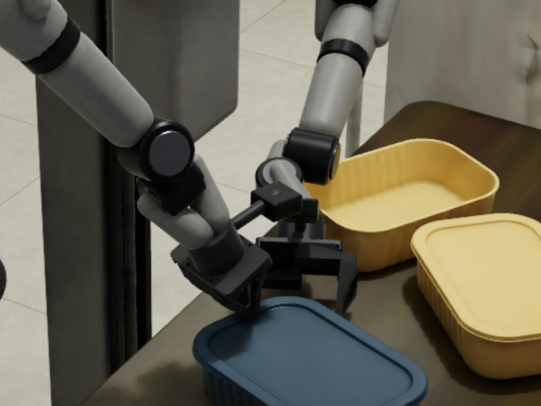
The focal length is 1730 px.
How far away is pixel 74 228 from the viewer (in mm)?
2258

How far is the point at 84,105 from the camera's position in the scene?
5.491 feet

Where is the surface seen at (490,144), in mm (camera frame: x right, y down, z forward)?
(305, -81, 2398)

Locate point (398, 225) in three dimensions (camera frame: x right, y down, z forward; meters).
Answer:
(0.154, 0.027, 2.080)

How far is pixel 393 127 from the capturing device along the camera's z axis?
2433mm

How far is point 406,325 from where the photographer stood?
201.8 centimetres

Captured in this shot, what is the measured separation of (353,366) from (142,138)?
1.118ft

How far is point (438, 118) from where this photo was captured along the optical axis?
2460mm

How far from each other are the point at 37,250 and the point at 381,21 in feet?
4.811

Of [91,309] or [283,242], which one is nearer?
[283,242]

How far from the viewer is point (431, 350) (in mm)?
1976

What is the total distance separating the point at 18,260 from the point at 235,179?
550 mm

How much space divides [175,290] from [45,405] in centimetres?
42.9

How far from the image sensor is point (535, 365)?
1927mm

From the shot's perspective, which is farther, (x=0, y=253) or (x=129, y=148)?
(x=0, y=253)

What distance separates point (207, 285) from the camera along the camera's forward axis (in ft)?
6.039

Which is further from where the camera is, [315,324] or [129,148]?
[315,324]
